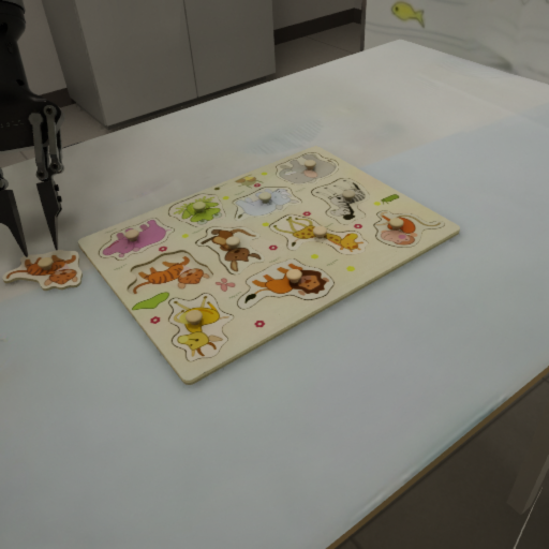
Operator: Find how much deeper the spot at pixel <72, 4> is than the wooden puzzle board at <176, 272> in this image.
Robot: ~64.2 inches.
Operator: the depth at the spot at pixel <443, 490>?
Robot: ~43.6 inches.
Operator: Work out how far the spot at pixel <493, 535> is from the camera's viewpoint.
Robot: ~40.7 inches.
Operator: Depth estimate for the spot at pixel <236, 292>, please.
Robot: ~18.2 inches.
Operator: I'd like the distance from the camera to the spot at pixel <225, 313>.
Robot: ~17.4 inches.
Operator: Report the point-to-point distance between the wooden puzzle board at <176, 272> and the spot at pixel <493, 535>.
Robot: ~34.5 inches.
Operator: Which of the spot at pixel <88, 31> or the spot at pixel <368, 176> is the shorter distance from the camera?
Robot: The spot at pixel <368, 176>.
